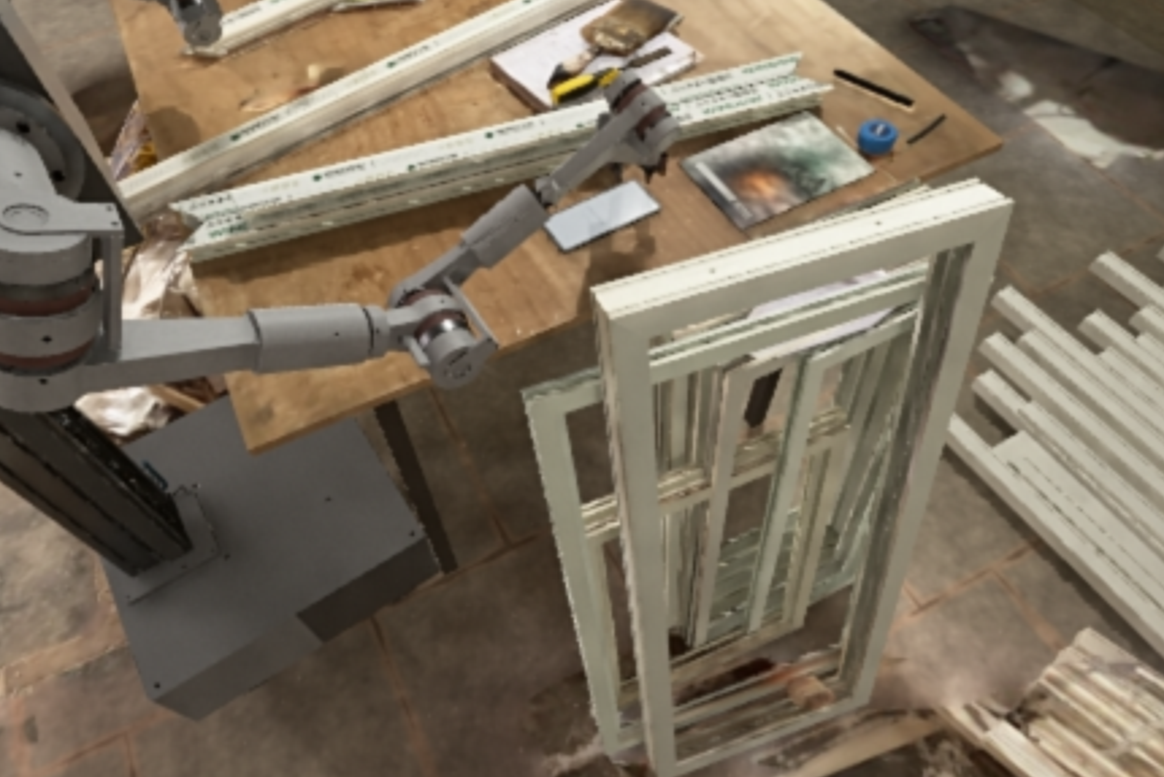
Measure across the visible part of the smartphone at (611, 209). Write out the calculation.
True span ≈ 18.1 cm
Opposite edges: (549, 238), (649, 193)
Apparent span = sqrt((649 - 549)^2 + (238 - 193)^2) = 110 px
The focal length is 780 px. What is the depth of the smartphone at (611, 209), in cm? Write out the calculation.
Distance from the camera = focal length * true span / apparent span = 780 * 18.1 / 110 = 128.3 cm
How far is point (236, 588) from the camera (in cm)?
150.1
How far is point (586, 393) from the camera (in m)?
0.963
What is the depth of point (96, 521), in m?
1.340
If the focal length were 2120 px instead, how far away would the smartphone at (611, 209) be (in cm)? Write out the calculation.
Distance from the camera = focal length * true span / apparent span = 2120 * 18.1 / 110 = 348.8 cm
